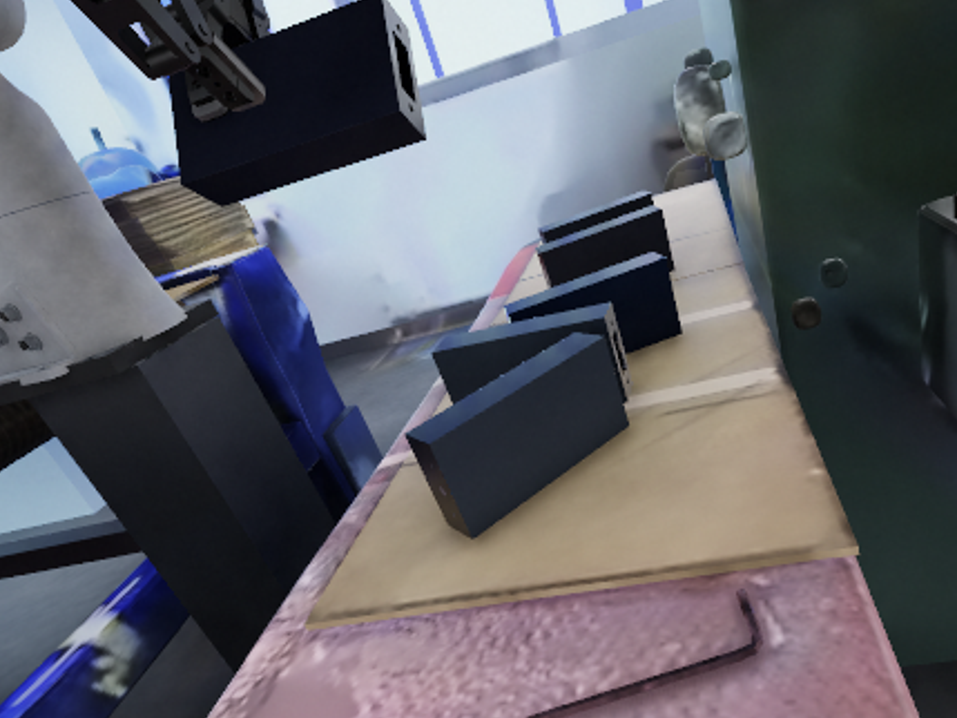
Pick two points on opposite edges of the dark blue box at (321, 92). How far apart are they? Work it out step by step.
Physical size ≈ 15.9 cm
Edges: (176, 141), (414, 61)
Apparent size = sqrt((414 - 176)^2 + (141 - 61)^2) = 251 px
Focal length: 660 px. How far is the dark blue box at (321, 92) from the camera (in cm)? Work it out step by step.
Distance = focal length * physical size / apparent size = 660 * 15.9 / 251 = 41.8 cm
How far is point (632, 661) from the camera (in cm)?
32.4
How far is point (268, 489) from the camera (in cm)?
78.4
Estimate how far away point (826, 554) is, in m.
0.34
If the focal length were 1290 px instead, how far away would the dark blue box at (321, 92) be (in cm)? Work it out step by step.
Distance = focal length * physical size / apparent size = 1290 * 15.9 / 251 = 81.7 cm
